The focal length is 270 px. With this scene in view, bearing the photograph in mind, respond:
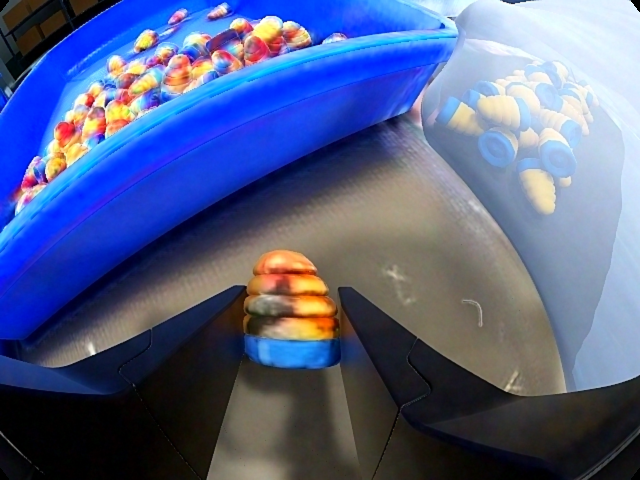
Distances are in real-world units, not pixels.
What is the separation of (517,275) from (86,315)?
0.749ft

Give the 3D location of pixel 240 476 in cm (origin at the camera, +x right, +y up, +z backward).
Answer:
(-3.2, -9.5, -7.6)

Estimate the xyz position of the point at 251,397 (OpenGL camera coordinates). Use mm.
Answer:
(-27, -62, -92)

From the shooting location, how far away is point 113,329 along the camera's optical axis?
102 mm

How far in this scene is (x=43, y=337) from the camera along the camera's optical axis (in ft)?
0.316

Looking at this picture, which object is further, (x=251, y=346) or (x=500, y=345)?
(x=500, y=345)

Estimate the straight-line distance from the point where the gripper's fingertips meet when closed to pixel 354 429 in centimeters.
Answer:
4.2

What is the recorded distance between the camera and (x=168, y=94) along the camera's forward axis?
15.7 cm

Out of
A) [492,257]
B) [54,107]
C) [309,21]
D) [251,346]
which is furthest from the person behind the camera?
[54,107]

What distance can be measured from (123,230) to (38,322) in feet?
0.322

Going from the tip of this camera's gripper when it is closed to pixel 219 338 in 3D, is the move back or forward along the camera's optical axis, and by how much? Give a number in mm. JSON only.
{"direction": "back", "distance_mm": 25}

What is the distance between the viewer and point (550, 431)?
0.011 m

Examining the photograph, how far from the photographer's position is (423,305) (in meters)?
0.107

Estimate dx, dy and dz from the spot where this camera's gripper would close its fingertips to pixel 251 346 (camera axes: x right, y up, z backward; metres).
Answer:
(-0.008, -0.009, 0.015)

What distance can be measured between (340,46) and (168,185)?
0.084 metres

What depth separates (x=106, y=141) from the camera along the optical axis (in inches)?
2.39

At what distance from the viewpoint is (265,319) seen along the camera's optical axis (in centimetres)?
6.4

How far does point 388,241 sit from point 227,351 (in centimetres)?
8.6

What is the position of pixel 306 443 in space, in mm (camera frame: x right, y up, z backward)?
(-5, -78, -83)

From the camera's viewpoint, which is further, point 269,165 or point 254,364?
point 269,165

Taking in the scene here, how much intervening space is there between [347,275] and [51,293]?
0.497ft

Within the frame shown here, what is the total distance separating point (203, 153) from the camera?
9.3 centimetres

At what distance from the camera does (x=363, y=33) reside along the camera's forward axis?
15.6 centimetres

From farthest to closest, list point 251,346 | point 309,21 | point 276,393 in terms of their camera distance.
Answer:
point 309,21 > point 276,393 > point 251,346

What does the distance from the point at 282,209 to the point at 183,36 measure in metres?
0.332

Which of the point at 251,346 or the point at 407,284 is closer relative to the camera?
the point at 251,346

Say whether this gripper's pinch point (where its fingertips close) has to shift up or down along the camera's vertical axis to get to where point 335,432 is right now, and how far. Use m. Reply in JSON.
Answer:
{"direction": "down", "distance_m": 0.054}
